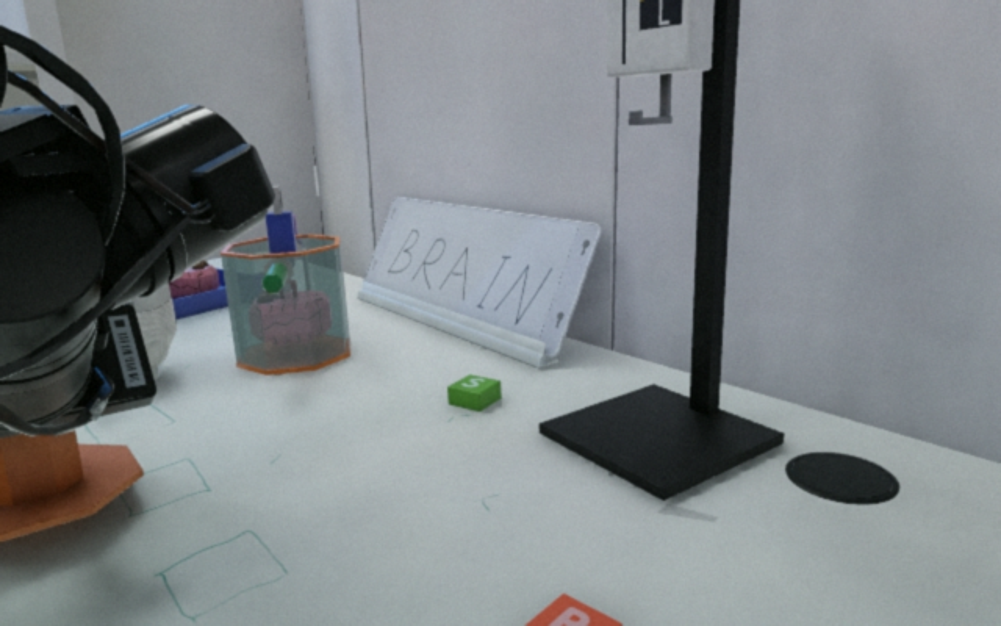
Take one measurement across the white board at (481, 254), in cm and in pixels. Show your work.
Actual span ≈ 13.5 cm
Opposite edges: (455, 336), (497, 209)
Span in the image = √((497 − 455)² + (336 − 209)²) = 134 px
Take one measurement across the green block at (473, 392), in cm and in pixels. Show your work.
Actual span ≈ 4.2 cm
Opposite edges: (447, 387), (501, 398)
Span in the image = √((501 − 447)² + (398 − 387)²) = 55 px
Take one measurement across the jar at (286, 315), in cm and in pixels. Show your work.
Actual span ≈ 10.2 cm
Opposite edges: (281, 253), (292, 372)
Span in the image = √((292 − 281)² + (372 − 253)²) = 120 px
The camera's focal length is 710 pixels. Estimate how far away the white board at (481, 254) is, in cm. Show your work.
Depth = focal length × actual span ÷ span in the image = 710 × 13.5 ÷ 134 = 71.5 cm
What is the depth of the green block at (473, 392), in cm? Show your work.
Depth = focal length × actual span ÷ span in the image = 710 × 4.2 ÷ 55 = 54.2 cm
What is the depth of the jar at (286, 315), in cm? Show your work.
Depth = focal length × actual span ÷ span in the image = 710 × 10.2 ÷ 120 = 60.3 cm
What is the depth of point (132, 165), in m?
0.25
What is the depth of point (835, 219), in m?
0.47
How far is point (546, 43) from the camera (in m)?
0.63
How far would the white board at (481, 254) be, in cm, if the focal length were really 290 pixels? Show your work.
Depth = focal length × actual span ÷ span in the image = 290 × 13.5 ÷ 134 = 29.2 cm
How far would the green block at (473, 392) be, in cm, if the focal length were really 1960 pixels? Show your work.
Depth = focal length × actual span ÷ span in the image = 1960 × 4.2 ÷ 55 = 149.7 cm
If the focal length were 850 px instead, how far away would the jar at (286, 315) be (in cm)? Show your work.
Depth = focal length × actual span ÷ span in the image = 850 × 10.2 ÷ 120 = 72.2 cm
